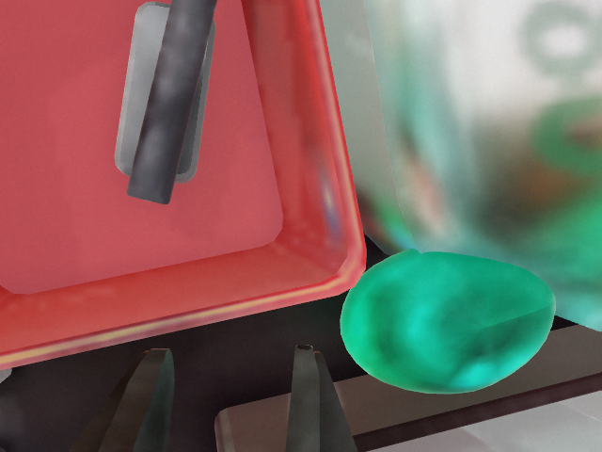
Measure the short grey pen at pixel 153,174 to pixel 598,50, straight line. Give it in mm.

95 mm

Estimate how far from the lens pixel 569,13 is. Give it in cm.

11.7 cm

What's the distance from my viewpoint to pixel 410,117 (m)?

0.119 m

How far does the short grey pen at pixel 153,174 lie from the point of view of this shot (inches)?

5.3 in

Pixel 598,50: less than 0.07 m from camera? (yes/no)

no

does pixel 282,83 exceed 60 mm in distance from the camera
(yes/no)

yes

